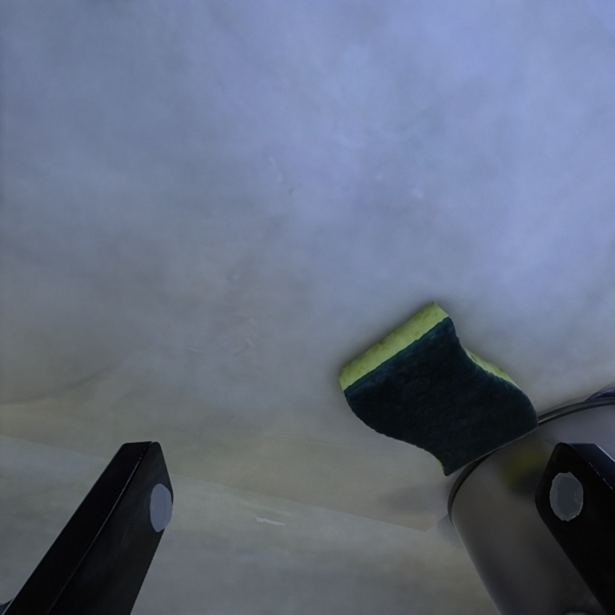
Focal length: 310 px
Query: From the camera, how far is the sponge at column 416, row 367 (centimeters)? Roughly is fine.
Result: 16 centimeters
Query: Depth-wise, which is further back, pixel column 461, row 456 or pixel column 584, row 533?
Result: pixel column 461, row 456
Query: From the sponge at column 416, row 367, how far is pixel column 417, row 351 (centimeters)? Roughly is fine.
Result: 1 centimeter
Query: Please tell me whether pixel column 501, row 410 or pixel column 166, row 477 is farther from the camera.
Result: pixel column 501, row 410
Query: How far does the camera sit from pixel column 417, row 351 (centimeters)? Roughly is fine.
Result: 15 centimeters
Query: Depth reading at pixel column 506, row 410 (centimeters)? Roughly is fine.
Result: 18 centimeters
